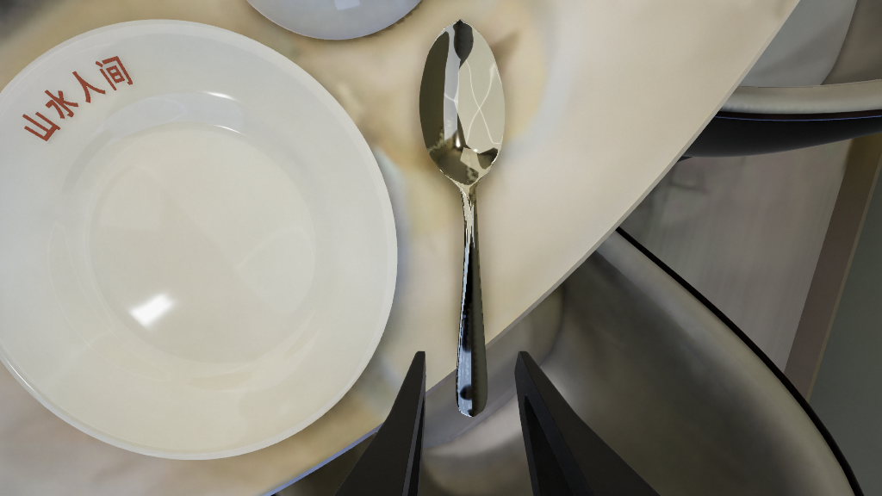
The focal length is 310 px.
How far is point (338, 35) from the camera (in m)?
0.152
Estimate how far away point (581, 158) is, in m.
0.161
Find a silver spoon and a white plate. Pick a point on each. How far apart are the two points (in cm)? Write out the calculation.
Silver spoon: at (455, 111), depth ≈ 15.7 cm
White plate: at (269, 215), depth ≈ 15.8 cm
Offset across the image ≈ 10.8 cm
Depth offset = 15.8 − 15.7 = 0.1 cm
Distance = √(offset across the image² + depth offset²) = √(10.8² + 0.1²) = 10.8 cm
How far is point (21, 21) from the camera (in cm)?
15.6
